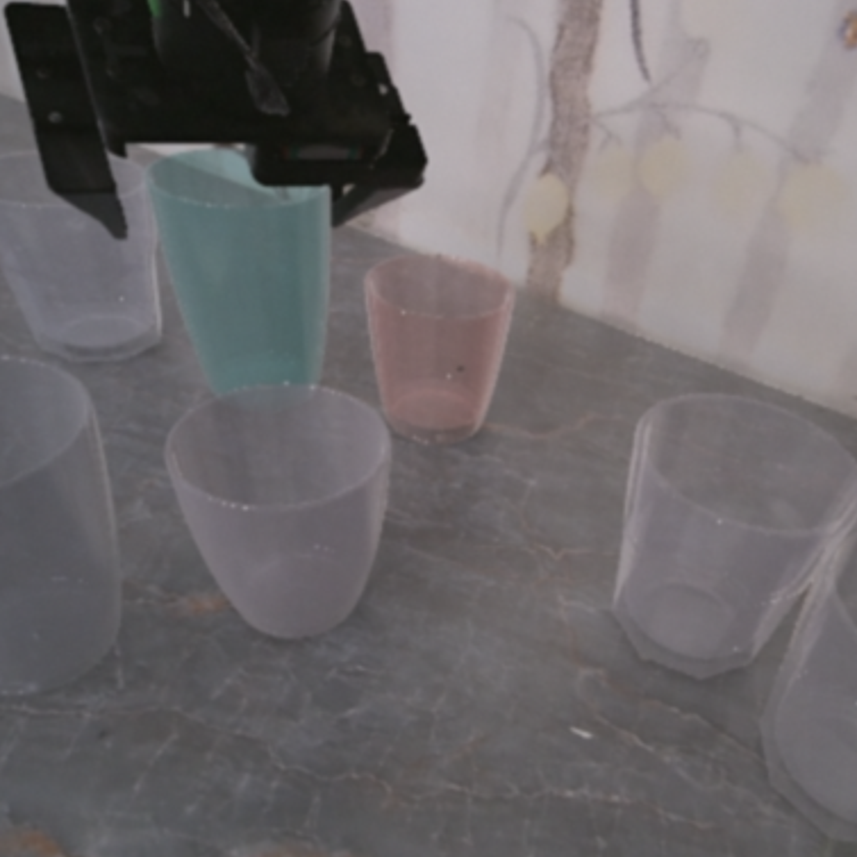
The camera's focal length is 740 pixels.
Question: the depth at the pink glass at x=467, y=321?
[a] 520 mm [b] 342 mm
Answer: [b]

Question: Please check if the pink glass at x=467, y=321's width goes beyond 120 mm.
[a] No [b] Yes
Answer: [a]

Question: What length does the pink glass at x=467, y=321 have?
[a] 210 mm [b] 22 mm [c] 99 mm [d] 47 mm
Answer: [c]

